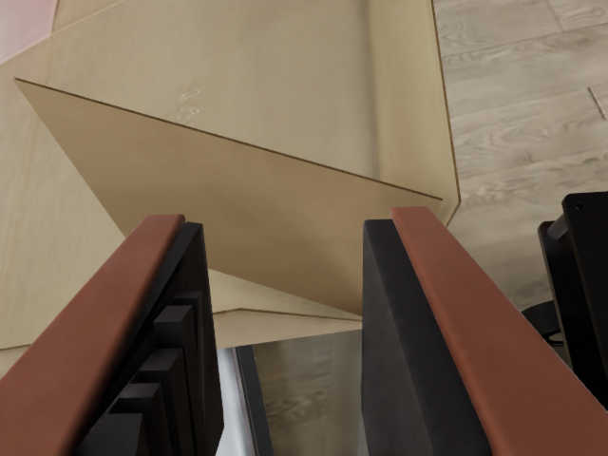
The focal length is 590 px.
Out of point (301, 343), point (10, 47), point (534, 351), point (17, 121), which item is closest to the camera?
point (534, 351)

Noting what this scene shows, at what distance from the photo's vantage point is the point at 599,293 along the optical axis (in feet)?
2.361

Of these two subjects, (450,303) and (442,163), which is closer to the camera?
(450,303)

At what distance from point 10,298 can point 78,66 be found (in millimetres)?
106

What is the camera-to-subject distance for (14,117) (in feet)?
0.899

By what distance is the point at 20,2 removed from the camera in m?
0.313

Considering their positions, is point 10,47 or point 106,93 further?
point 10,47

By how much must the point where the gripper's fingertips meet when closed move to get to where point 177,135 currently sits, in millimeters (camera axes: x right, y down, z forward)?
(-19, -26, 27)

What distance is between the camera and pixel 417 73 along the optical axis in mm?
115

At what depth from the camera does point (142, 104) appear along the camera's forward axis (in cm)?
23.2

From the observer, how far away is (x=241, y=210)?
0.376 feet

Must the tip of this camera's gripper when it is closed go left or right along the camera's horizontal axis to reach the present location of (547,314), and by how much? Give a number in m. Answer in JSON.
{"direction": "right", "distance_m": 0.385}

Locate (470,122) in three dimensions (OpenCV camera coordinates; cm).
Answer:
(35.9, -22.8, 127.3)

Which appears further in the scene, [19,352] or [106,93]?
[106,93]

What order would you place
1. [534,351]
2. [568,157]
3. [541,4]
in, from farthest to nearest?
1. [541,4]
2. [568,157]
3. [534,351]

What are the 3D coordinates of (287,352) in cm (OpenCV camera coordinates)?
(-3.0, 22.8, 108.1)

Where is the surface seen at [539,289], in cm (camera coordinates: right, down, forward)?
(44.7, 11.7, 112.4)

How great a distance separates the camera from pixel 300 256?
0.127 metres

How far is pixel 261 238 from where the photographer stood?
0.411ft

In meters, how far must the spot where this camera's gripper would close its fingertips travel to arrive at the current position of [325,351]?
1.036

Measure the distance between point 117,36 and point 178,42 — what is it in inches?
1.52

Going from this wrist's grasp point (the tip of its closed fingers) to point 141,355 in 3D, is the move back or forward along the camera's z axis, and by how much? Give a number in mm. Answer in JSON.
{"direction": "back", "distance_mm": 28}

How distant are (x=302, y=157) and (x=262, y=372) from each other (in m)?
0.929

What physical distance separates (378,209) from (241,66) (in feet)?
0.439

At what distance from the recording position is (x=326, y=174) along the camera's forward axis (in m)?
0.091

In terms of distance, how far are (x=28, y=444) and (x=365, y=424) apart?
4.4cm

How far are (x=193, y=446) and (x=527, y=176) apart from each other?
1271 mm
